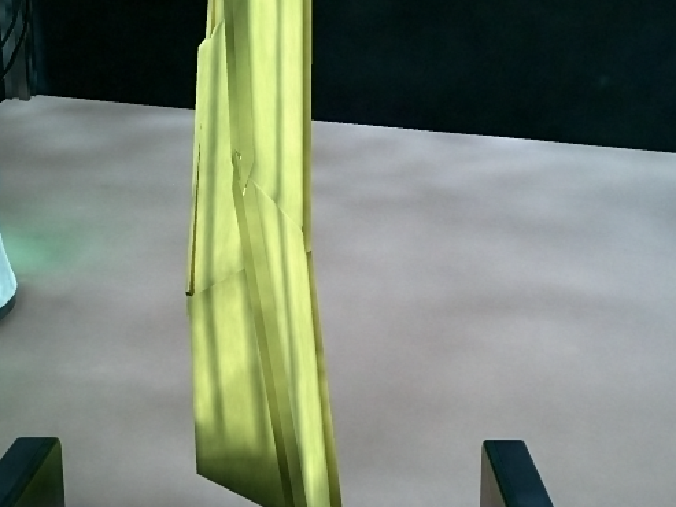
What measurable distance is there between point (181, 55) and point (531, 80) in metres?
0.546

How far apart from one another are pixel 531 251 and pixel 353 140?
405mm

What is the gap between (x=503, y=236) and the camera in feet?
3.478

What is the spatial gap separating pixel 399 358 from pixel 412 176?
463 mm

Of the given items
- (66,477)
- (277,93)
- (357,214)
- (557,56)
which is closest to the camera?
(277,93)

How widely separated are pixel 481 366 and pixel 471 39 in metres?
0.723

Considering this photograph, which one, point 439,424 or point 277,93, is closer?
point 277,93

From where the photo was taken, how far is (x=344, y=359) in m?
0.797

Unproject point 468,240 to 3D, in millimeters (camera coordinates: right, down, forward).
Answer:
(148, -15, 1043)

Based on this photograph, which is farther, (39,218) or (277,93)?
(39,218)

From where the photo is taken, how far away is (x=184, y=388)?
0.743 meters

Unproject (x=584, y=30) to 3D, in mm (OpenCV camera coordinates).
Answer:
(371, -335, 1369)

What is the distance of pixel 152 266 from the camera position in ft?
3.064

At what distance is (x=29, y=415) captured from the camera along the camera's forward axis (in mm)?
697

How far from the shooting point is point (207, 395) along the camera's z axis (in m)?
0.248

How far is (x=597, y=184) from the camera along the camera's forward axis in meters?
1.240

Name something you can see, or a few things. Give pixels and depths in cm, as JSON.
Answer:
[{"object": "striped yellow cloth", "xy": [269, 3], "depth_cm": 18.1}]

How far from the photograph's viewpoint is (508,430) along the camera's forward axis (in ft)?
2.357
